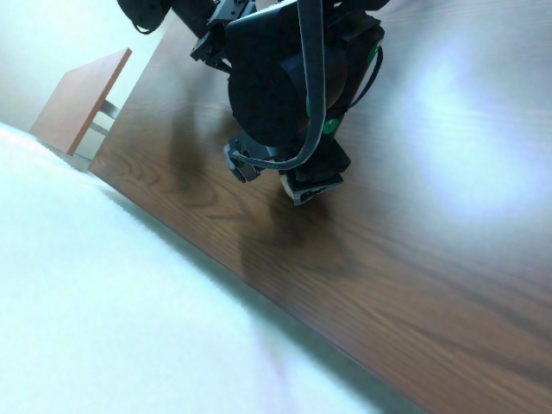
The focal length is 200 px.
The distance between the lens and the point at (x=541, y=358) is 18.9 cm.
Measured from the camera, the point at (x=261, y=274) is 31.5 cm away.
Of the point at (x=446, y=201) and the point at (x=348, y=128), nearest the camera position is the point at (x=446, y=201).
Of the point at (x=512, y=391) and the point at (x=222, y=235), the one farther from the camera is the point at (x=222, y=235).
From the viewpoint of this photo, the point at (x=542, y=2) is 27.8 cm away.
